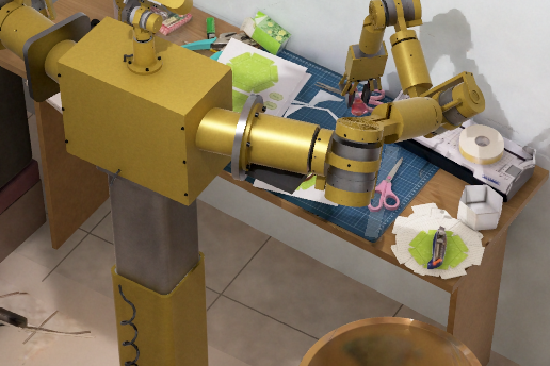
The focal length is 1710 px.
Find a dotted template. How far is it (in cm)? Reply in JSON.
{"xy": [470, 239], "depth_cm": 391.0}
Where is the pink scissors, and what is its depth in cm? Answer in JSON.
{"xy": [388, 193], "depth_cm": 399.6}
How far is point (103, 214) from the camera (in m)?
4.96
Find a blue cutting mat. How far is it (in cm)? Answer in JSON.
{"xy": [413, 169], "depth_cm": 407.4}
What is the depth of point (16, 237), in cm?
482.7
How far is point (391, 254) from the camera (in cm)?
387.4
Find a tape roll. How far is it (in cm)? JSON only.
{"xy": [486, 133], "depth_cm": 405.1}
